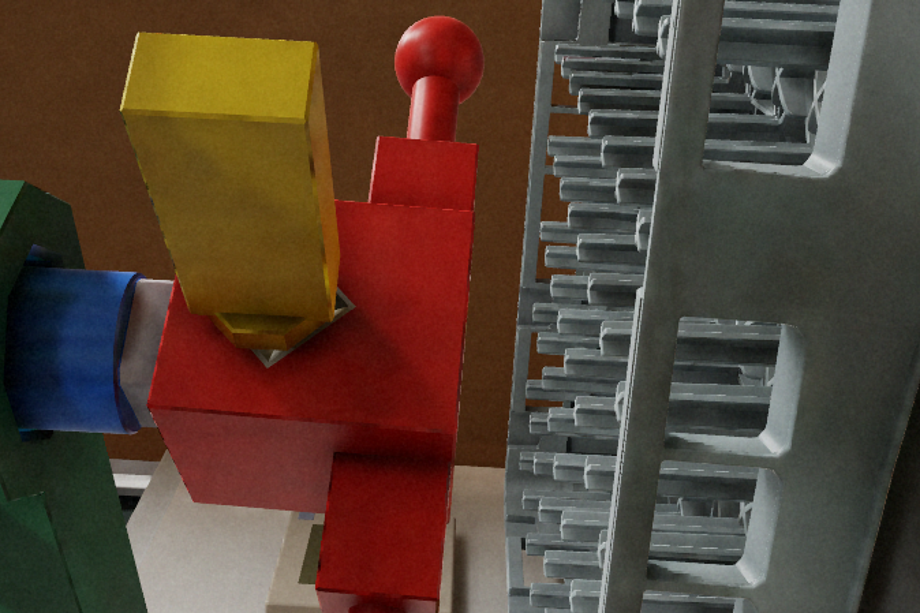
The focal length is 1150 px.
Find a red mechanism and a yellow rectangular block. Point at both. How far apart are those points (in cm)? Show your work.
Red mechanism: pixel (388, 489), depth ≈ 11.5 cm
Yellow rectangular block: pixel (212, 105), depth ≈ 8.5 cm
Gap in the image plane ≈ 3.3 cm
Depth gap = 11.5 - 8.5 = 3.0 cm
Total distance = sqrt(gap in the image plane^2 + depth gap^2) = sqrt(3.3^2 + 3.0^2) = 4.5 cm
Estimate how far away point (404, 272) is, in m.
0.118
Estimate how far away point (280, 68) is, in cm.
8.7
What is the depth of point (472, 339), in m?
0.927
